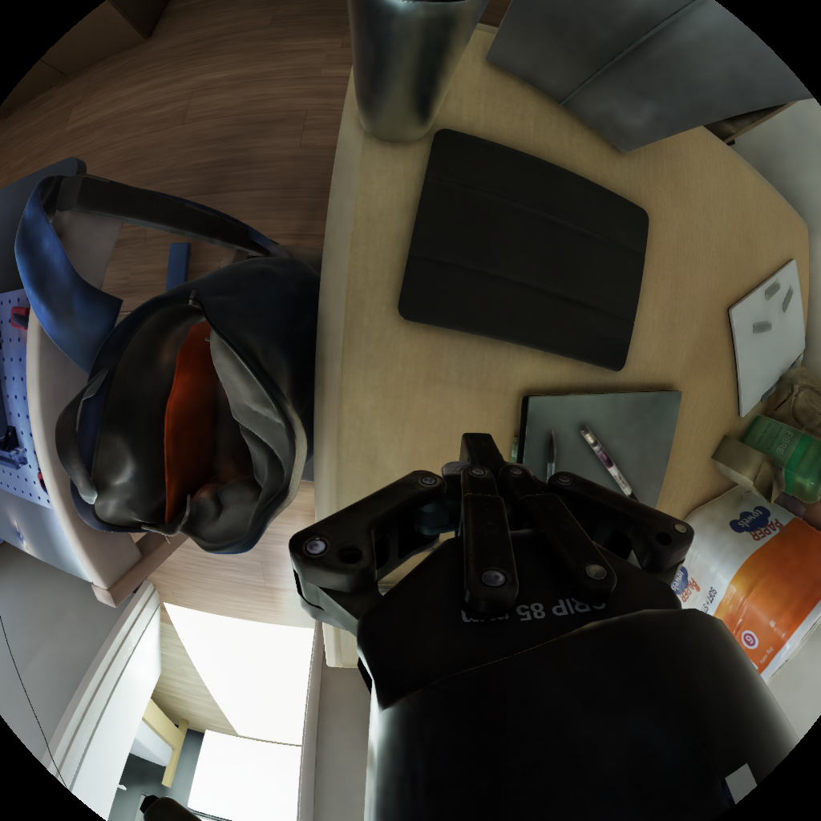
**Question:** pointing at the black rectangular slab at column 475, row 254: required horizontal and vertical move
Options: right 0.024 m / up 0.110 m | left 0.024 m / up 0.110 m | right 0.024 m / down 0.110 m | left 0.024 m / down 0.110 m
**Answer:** right 0.024 m / up 0.110 m

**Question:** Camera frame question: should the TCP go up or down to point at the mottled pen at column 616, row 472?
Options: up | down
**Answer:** down

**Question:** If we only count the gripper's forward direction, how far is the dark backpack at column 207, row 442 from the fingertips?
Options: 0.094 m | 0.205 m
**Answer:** 0.205 m

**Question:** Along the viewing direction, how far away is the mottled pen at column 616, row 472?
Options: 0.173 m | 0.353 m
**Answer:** 0.353 m

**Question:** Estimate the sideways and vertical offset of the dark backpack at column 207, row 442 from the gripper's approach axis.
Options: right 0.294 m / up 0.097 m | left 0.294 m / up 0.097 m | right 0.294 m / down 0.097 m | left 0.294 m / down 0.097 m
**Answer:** left 0.294 m / down 0.097 m

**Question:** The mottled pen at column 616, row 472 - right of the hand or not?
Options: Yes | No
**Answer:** Yes

